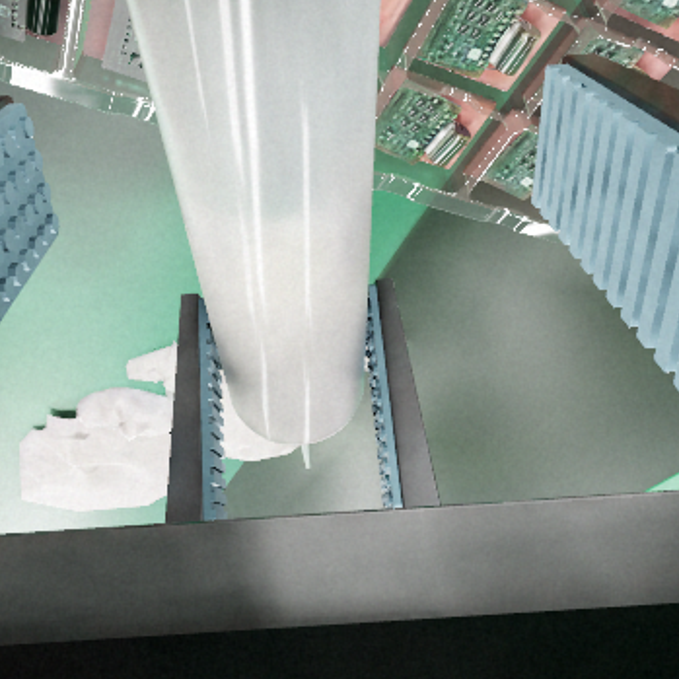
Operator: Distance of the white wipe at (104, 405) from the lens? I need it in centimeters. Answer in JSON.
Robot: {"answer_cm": 67.3}
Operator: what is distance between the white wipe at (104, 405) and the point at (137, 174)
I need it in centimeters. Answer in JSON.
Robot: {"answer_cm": 30.0}
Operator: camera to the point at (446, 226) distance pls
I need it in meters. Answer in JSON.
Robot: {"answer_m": 0.522}
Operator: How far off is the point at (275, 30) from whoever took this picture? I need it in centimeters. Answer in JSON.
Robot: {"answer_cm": 9.7}
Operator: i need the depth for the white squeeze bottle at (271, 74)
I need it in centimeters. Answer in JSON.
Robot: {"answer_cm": 10.3}
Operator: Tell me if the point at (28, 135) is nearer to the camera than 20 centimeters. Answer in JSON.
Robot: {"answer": true}
